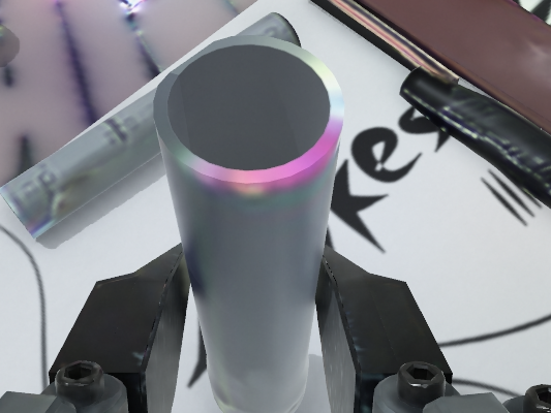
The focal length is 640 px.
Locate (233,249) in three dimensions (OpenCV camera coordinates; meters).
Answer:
(-0.006, 0.007, 0.098)

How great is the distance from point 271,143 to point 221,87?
0.055ft

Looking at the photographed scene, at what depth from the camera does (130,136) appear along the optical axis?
8.87 inches

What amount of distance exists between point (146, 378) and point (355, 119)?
0.613 ft

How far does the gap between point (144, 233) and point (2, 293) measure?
51mm

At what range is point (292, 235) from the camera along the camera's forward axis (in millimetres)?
97

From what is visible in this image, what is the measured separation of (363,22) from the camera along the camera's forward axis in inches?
10.55

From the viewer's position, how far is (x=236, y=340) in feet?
0.425

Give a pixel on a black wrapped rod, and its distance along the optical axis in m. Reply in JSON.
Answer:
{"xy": [532, 169], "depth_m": 0.230}

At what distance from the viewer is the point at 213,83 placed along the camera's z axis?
0.326 ft

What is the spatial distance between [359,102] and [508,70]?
0.059 meters

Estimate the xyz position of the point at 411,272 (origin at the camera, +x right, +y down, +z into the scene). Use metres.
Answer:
(0.046, 0.022, 0.218)

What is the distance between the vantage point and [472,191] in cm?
23.4

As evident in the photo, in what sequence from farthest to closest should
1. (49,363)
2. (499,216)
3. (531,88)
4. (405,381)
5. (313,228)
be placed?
(531,88)
(499,216)
(49,363)
(313,228)
(405,381)

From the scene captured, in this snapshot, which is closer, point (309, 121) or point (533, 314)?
point (309, 121)

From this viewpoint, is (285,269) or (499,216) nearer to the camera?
(285,269)

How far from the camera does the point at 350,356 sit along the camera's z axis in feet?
0.273

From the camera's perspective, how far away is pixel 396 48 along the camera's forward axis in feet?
0.857
